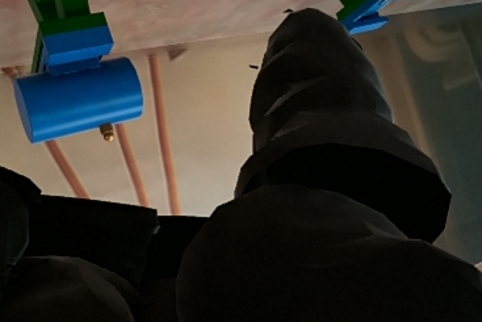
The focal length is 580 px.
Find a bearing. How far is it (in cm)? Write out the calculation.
Pixel: (40, 105)
Endpoints: (14, 96), (141, 92)
Size in the image = sqrt((141 - 14)^2 + (96 - 92)^2) = 127 px
True size ≈ 4.9 cm
Depth = focal length * true size / size in the image = 580 * 4.9 / 127 = 22.4 cm
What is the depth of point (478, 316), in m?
0.048
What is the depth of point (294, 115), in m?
0.072
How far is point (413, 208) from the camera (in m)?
0.077
